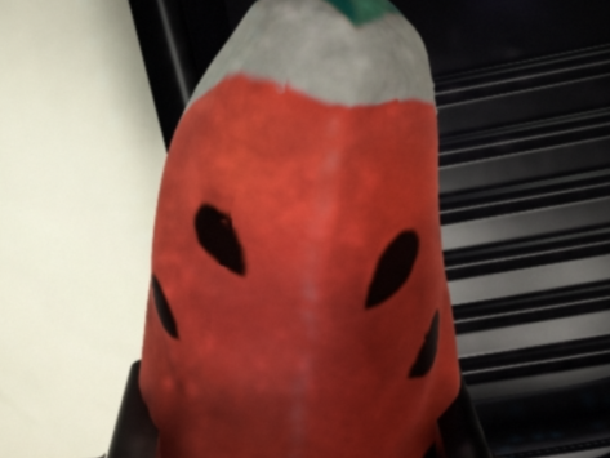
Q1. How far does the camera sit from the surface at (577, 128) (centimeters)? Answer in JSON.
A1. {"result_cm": 29.0}

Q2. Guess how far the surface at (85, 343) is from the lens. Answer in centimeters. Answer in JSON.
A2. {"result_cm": 32.6}

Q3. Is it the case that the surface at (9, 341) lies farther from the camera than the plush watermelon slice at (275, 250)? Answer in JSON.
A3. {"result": true}

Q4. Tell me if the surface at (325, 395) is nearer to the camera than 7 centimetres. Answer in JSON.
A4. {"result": false}

